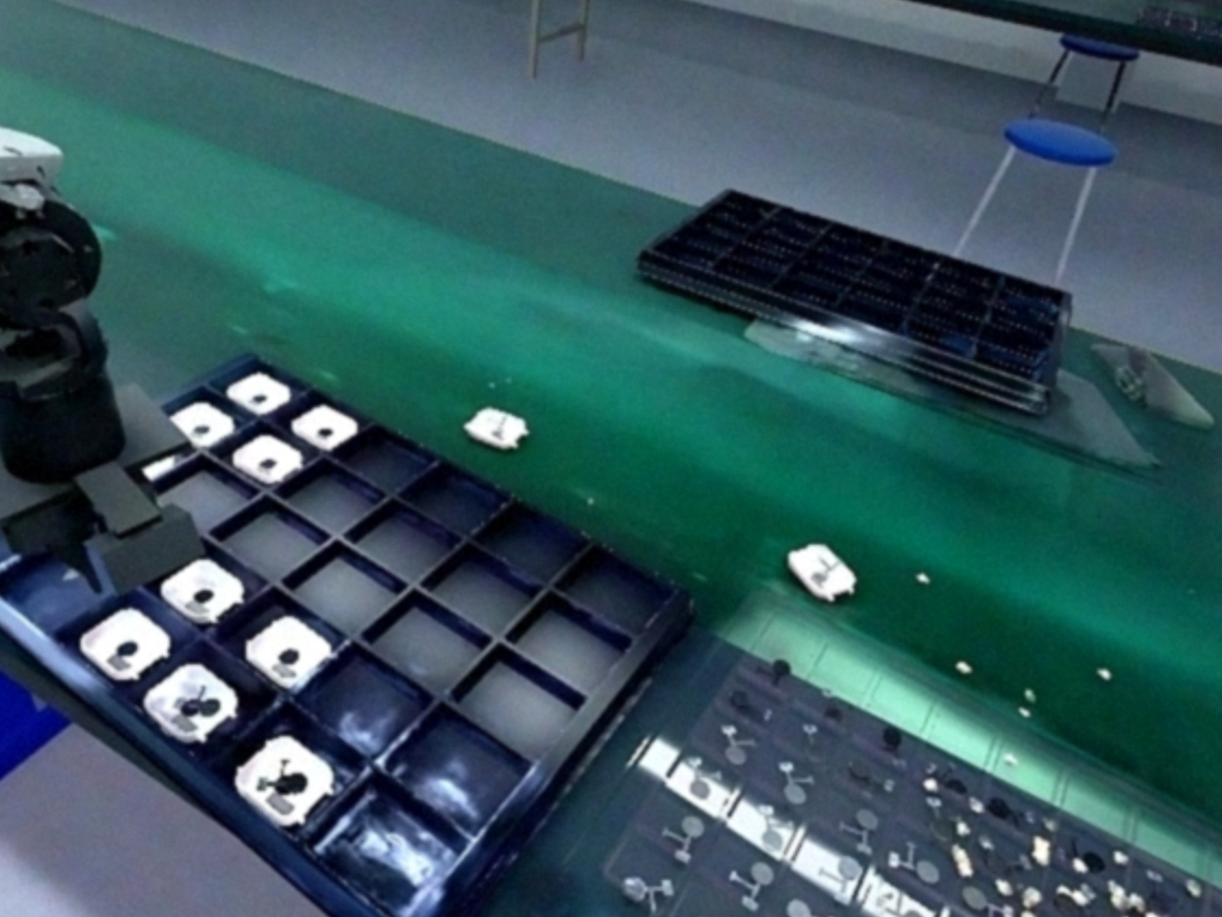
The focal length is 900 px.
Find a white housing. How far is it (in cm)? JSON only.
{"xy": [288, 637], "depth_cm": 59.0}
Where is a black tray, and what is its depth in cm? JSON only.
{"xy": [401, 854], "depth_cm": 48.6}
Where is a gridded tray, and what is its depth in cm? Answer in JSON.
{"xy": [1048, 769], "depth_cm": 58.4}
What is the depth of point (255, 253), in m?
1.038
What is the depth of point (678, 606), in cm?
62.9
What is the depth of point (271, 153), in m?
1.267
